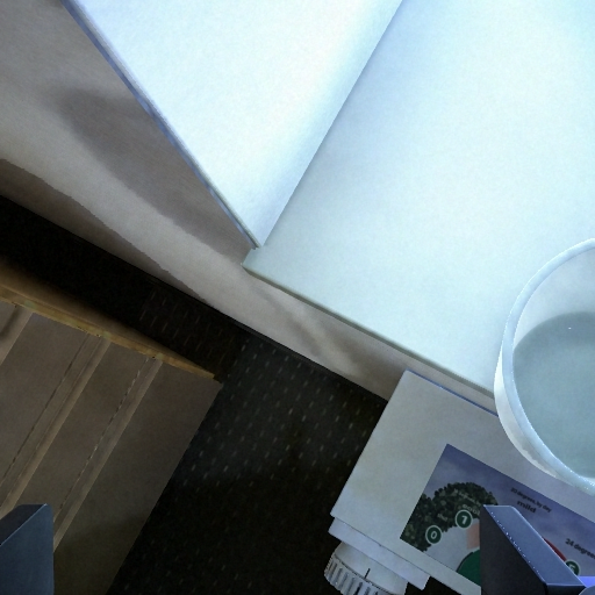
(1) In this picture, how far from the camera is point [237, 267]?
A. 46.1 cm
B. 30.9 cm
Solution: A.
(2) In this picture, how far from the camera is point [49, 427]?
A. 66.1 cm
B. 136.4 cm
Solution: A.
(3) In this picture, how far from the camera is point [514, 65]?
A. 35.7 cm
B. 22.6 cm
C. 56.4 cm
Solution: A.
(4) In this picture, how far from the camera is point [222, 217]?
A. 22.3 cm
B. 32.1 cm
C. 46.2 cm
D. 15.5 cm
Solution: B.
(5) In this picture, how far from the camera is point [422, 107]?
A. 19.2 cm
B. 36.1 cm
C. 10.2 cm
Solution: B.
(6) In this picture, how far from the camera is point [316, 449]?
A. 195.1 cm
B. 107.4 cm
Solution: B.
